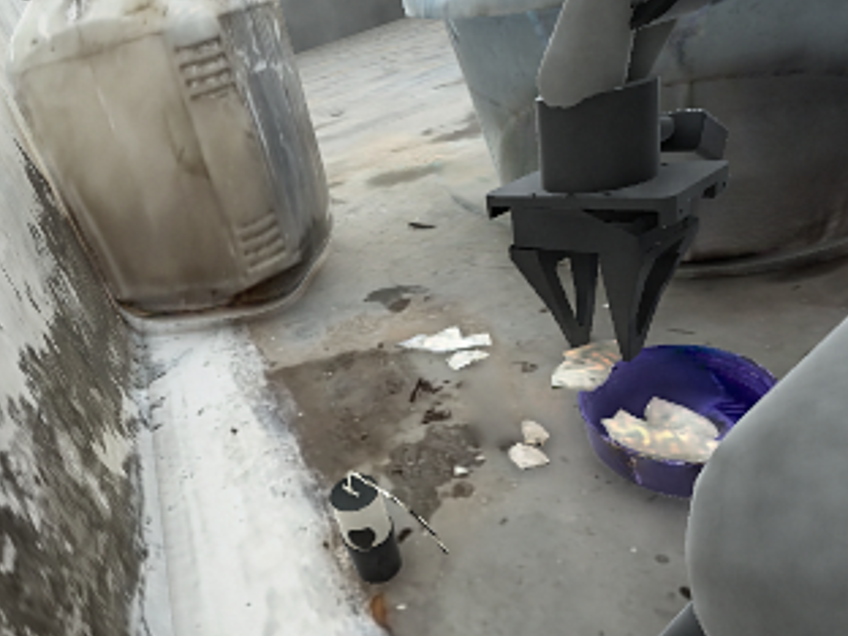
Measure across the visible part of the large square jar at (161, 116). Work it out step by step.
Physical size ≈ 27.4 cm
Edge pixels: (38, 152), (298, 77)
Size in the image = √((298 − 38)² + (152 − 77)²) = 271 px
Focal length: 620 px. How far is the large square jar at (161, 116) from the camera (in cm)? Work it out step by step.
Depth = focal length × physical size / size in the image = 620 × 27.4 / 271 = 62.7 cm
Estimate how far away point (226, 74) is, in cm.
54.7
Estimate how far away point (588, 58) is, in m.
0.268
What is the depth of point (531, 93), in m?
0.490
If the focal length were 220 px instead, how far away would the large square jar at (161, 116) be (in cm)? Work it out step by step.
Depth = focal length × physical size / size in the image = 220 × 27.4 / 271 = 22.2 cm
